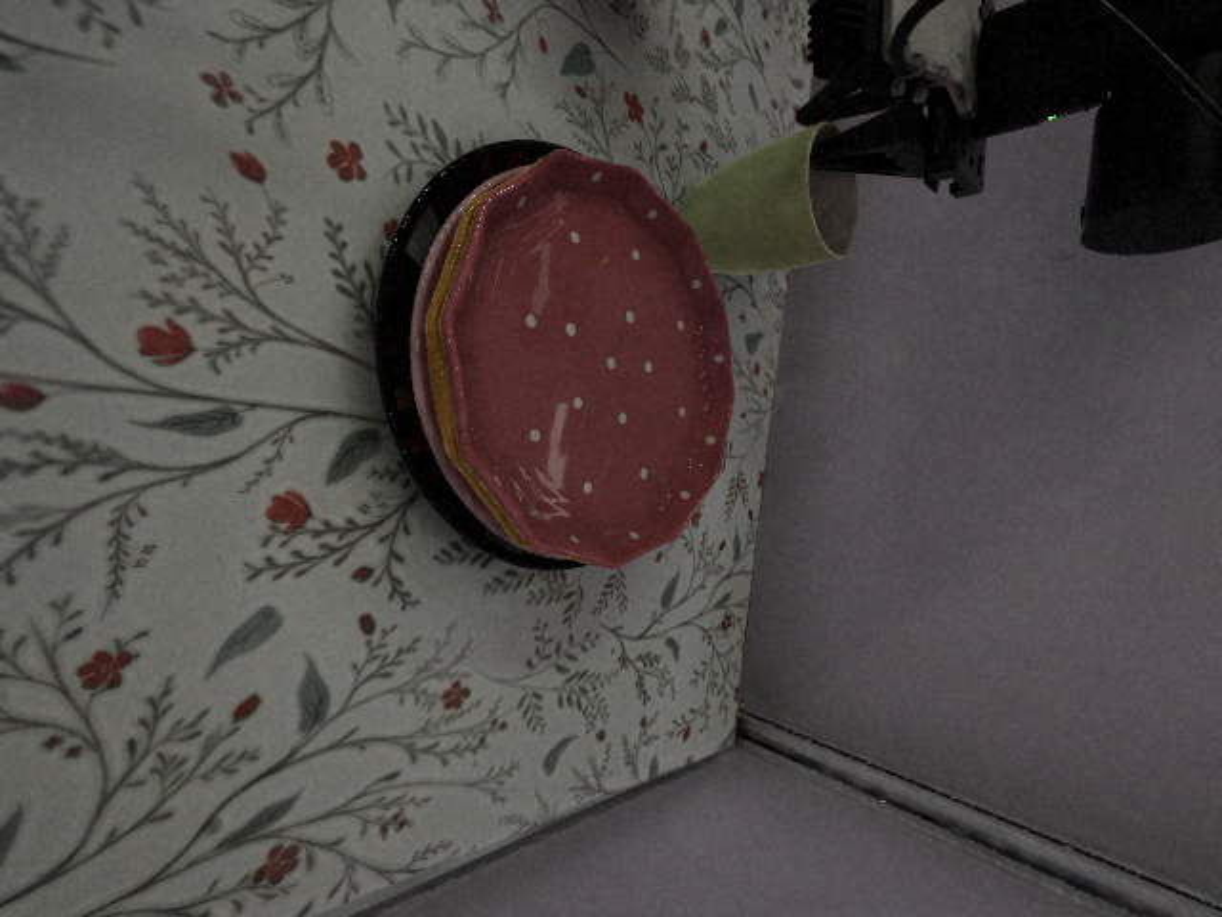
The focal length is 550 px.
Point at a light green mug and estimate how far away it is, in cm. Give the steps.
Position in the image: (774, 228)
Endpoints: (751, 150), (797, 267)
Span in the image = √((797 - 751)² + (267 - 150)²) = 126 px
Real span ≈ 7.9 cm
Depth = focal length · real span / span in the image = 550 · 7.9 / 126 = 34.5 cm
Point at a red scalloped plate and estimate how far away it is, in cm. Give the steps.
Position in the image: (548, 339)
Endpoints: (556, 149), (620, 567)
Span in the image = √((620 - 556)² + (567 - 149)²) = 423 px
Real span ≈ 19.6 cm
Depth = focal length · real span / span in the image = 550 · 19.6 / 423 = 25.5 cm
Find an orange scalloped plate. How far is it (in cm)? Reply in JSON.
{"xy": [440, 402], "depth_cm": 21.4}
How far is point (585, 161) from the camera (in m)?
0.250
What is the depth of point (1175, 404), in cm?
37.9
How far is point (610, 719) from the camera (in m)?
0.371
